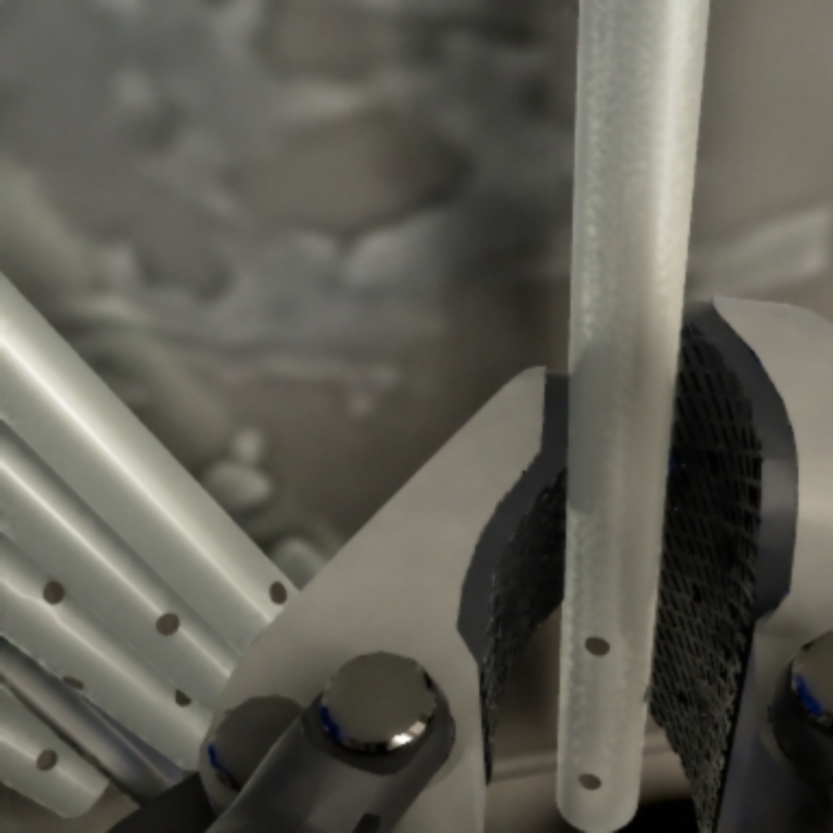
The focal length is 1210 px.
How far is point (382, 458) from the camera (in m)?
0.154
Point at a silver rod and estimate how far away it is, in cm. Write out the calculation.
Location: (148, 478)
Edge pixels: (84, 498), (153, 434)
Apparent size = √((153 − 84)² + (498 − 434)²) = 94 px
Real size ≈ 1.1 cm
Distance from the camera = focal length × real size / apparent size = 1210 × 1.1 / 94 = 14.2 cm
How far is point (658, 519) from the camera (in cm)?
13.4
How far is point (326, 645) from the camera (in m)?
0.098
